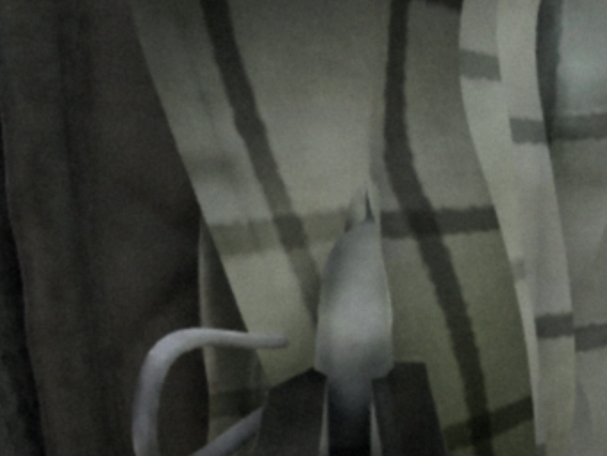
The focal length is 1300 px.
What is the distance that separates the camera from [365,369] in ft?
0.49

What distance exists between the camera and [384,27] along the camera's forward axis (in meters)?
0.16

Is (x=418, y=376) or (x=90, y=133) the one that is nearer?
(x=418, y=376)

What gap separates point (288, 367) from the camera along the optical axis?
0.497 ft

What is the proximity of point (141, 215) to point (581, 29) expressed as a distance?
73 millimetres

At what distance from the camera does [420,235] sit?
0.17 metres

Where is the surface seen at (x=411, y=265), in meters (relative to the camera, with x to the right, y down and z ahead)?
(0.015, 0.005, 0.175)

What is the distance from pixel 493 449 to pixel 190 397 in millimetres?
47

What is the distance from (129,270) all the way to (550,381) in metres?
0.07

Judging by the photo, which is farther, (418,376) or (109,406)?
(109,406)

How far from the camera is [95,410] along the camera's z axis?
196 mm

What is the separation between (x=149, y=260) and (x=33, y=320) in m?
0.02

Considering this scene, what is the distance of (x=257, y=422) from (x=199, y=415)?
0.06 m

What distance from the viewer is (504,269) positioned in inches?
7.54

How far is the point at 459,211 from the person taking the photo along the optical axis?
180mm

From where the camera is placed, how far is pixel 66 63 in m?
0.18

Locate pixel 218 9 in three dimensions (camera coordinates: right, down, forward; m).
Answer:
(-0.009, -0.022, 0.133)

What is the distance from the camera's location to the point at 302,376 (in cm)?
15.3

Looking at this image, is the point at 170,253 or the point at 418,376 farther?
the point at 170,253

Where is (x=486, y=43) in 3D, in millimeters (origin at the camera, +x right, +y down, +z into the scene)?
(25, -26, 180)

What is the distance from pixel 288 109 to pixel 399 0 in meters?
0.03
